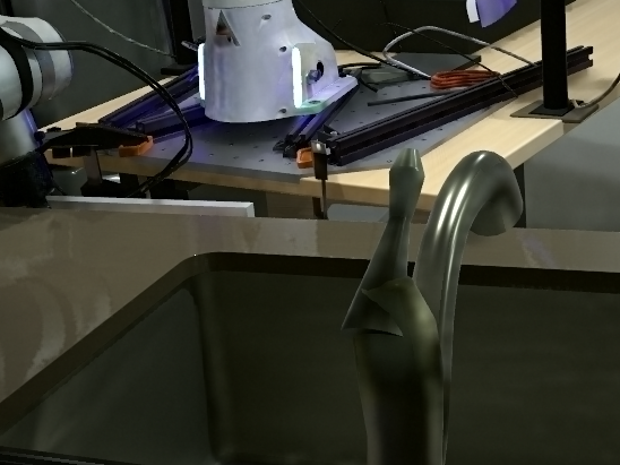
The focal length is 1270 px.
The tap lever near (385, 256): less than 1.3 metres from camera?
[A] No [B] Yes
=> B
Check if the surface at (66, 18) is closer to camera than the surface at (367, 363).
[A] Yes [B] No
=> B
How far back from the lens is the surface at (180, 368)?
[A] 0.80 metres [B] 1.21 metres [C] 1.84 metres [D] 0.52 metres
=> B
